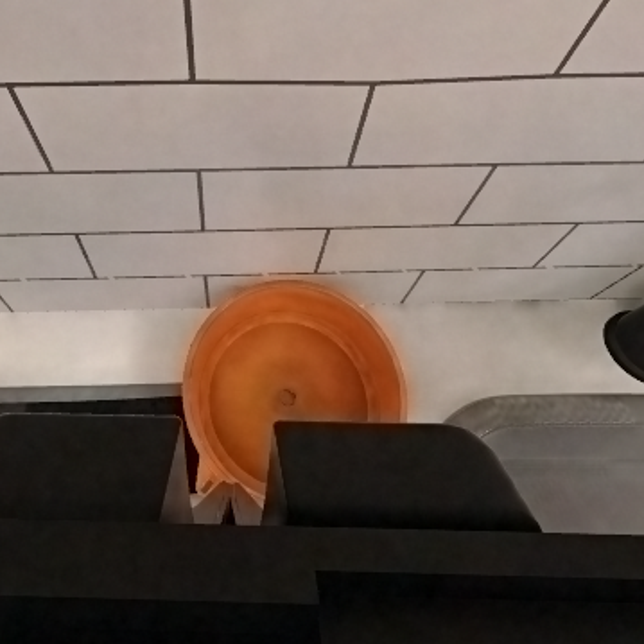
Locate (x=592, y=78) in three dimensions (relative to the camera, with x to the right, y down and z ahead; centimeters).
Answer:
(7.2, -6.9, 13.7)

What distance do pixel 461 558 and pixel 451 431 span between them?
1.3 cm

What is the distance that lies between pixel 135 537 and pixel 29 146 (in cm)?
13.3

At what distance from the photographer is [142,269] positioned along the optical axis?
203 mm

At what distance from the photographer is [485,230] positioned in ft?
0.683

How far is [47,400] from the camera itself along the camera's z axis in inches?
8.39

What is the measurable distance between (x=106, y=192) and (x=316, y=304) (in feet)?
0.377

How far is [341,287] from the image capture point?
0.243m

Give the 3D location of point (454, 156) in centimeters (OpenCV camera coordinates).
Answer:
(4.1, -5.6, 16.1)

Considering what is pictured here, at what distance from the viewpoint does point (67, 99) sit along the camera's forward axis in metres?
0.111

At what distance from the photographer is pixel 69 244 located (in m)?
0.177

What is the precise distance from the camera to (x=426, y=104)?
13.6cm

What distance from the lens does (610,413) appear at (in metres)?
0.260

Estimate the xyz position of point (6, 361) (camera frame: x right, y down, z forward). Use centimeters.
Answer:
(-15.1, 1.7, 21.8)

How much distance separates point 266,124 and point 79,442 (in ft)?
0.369

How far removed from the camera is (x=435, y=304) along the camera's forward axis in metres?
0.271
